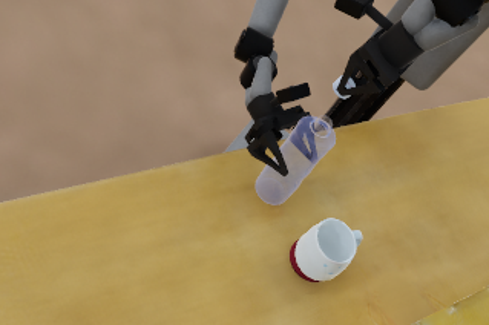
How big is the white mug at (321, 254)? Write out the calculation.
Physical size ≈ 11.4 cm
Endpoints: (303, 272), (349, 227)
Size in the image = √((349 − 303)² + (272 − 227)²) = 64 px
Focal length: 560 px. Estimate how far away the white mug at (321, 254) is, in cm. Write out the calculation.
Distance from the camera = focal length × physical size / size in the image = 560 × 11.4 / 64 = 99.8 cm
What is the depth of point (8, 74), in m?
1.893
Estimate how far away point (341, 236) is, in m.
1.019
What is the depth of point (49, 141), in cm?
183.1
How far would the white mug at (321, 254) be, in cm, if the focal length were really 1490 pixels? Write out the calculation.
Distance from the camera = focal length × physical size / size in the image = 1490 × 11.4 / 64 = 265.4 cm
